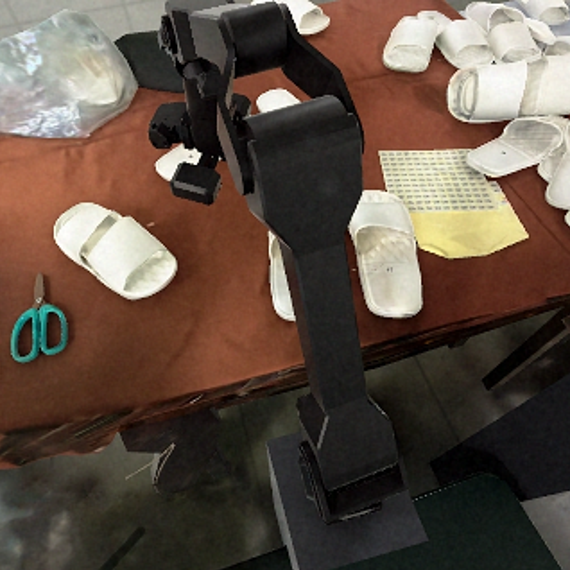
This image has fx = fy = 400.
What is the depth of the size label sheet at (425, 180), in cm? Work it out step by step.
Actual size ~ 17.0 cm
Edge pixels: (385, 182), (485, 179)
Size in the image = sqrt((485 - 385)**2 + (182 - 179)**2) = 100 px
Depth = focal length * actual size / size in the image = 400 * 17.0 / 100 = 68.0 cm
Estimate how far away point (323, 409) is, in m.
0.330
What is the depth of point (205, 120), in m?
0.500
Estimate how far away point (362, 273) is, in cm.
59.8
